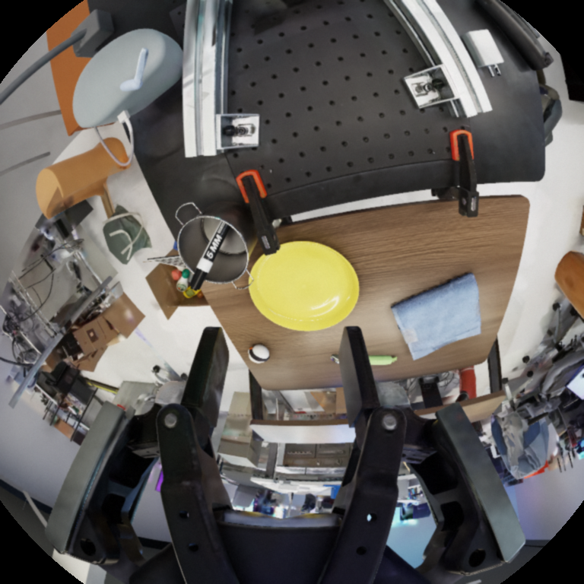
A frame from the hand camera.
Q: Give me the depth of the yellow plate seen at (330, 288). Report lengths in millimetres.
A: 414 millimetres
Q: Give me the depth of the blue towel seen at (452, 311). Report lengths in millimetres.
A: 389 millimetres
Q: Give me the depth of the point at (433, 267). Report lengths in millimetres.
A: 369 millimetres
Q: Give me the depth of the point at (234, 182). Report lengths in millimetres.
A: 297 millimetres
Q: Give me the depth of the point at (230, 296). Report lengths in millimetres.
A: 459 millimetres
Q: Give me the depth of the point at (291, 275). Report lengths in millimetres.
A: 407 millimetres
